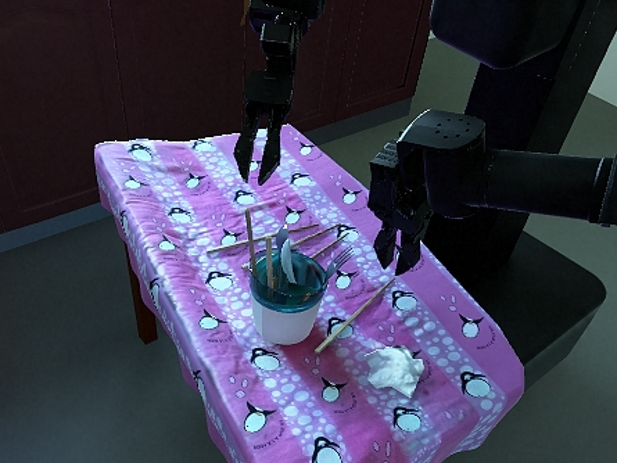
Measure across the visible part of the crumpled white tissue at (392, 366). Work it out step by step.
Real size ~ 8.9 cm
Edges: (366, 359), (420, 375)
Apparent size = sqrt((420 - 366)**2 + (375 - 359)**2) = 56 px
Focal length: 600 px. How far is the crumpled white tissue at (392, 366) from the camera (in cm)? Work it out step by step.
Depth = focal length * real size / apparent size = 600 * 8.9 / 56 = 95.4 cm
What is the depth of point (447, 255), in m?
1.40
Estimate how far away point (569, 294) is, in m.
1.41
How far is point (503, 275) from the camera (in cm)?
144.3
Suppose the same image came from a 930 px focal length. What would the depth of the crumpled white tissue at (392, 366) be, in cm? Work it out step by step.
Depth = focal length * real size / apparent size = 930 * 8.9 / 56 = 147.8 cm
